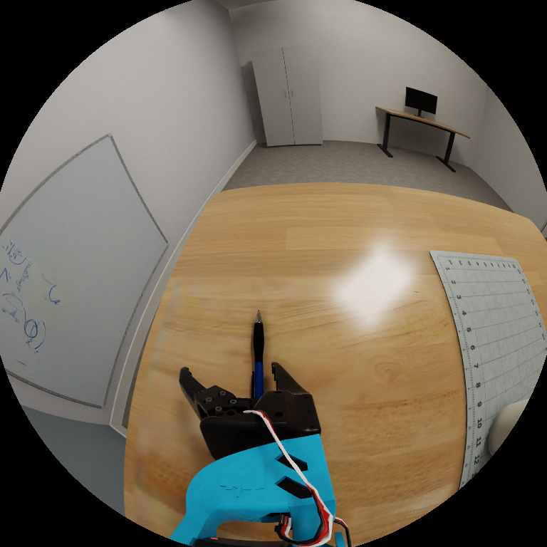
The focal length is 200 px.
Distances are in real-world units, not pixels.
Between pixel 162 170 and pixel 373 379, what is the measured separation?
1538 mm

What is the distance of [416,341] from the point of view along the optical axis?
0.175 metres

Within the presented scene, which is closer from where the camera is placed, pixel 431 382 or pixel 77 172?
pixel 431 382

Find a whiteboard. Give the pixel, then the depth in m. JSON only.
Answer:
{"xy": [70, 245], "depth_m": 0.538}

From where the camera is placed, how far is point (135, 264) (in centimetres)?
98.3

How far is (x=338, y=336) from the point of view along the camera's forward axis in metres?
0.199

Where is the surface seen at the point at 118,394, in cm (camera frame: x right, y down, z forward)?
(-89.8, 70.4, 73.1)

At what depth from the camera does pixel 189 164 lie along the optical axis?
139.3cm

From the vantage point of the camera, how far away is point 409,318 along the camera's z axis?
0.194m

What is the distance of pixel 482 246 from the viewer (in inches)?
9.16

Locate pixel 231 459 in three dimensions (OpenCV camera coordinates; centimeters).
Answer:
(-1.9, 8.5, 6.0)

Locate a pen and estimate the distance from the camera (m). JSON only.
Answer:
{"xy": [255, 384], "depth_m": 0.171}

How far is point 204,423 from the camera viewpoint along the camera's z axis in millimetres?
76

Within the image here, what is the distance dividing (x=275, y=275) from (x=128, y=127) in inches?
51.25

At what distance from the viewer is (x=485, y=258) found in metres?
0.213

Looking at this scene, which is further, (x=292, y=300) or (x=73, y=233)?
(x=73, y=233)

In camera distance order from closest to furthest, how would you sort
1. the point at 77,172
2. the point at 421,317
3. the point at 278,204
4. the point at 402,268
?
1. the point at 421,317
2. the point at 402,268
3. the point at 278,204
4. the point at 77,172

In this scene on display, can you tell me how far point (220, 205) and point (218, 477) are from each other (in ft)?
1.393

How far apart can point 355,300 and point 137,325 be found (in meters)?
1.252
